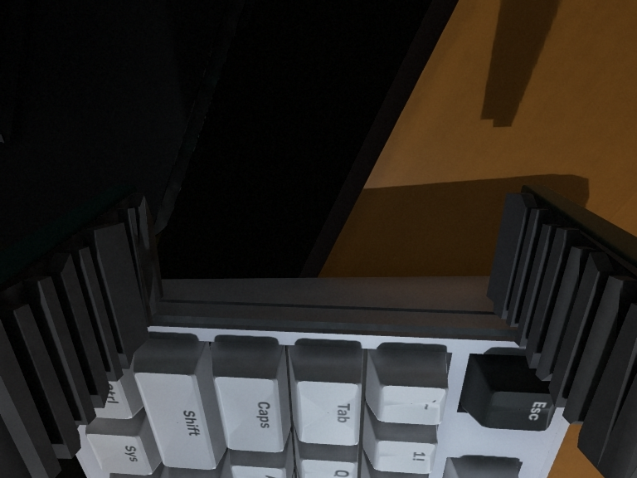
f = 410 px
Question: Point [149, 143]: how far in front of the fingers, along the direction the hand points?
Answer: 39.7 centimeters

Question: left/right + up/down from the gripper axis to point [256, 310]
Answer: left: 1.7 centimeters and down: 2.4 centimeters

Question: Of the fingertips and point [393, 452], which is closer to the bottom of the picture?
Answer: point [393, 452]

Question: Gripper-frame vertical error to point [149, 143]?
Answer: down: 6.5 centimeters

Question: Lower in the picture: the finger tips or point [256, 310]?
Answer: point [256, 310]

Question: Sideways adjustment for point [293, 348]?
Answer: left: 0.8 centimeters

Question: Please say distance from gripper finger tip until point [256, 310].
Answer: 3.1 centimeters

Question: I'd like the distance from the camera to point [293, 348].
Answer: 10.0 centimeters

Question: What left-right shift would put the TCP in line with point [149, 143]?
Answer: left: 19.9 centimeters

